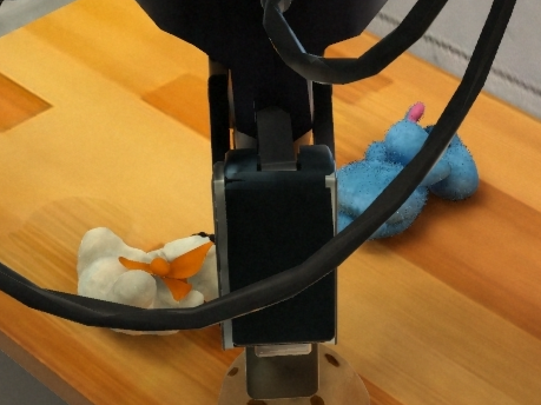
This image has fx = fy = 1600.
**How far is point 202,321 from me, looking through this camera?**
About 11.8 inches.

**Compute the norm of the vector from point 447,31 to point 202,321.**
About 17.7 inches.

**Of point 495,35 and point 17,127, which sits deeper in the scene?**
Point 17,127.

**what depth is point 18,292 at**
About 12.2 inches.

